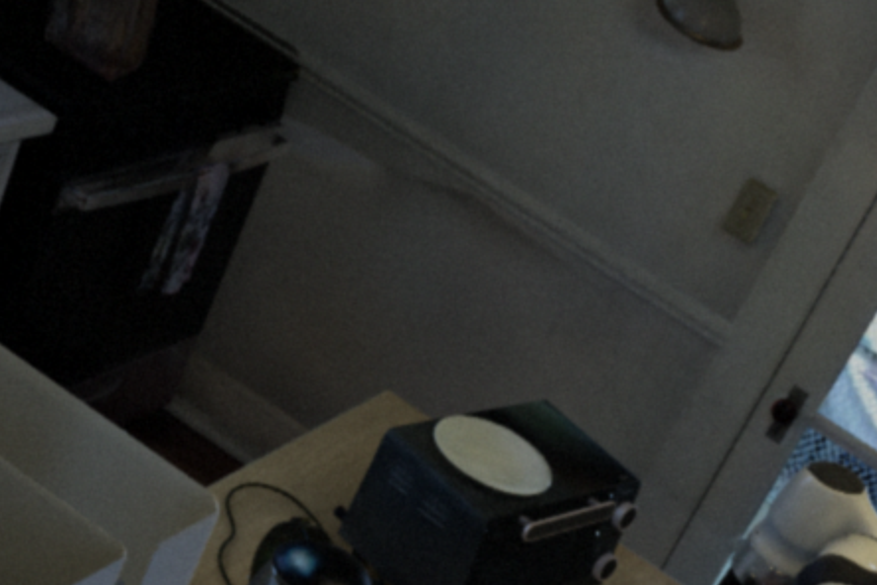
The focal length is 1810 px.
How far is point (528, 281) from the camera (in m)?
3.915
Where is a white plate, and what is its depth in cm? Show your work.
Location: (492, 467)
Edge pixels: (435, 427), (549, 484)
Span in pixels = √((549 - 435)² + (484 - 427)²) = 127 px
True span ≈ 17.3 cm
Distance from the camera = focal length · true span / span in pixels = 1810 · 17.3 / 127 = 246.6 cm
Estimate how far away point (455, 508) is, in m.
2.382
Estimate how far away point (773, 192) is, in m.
3.644
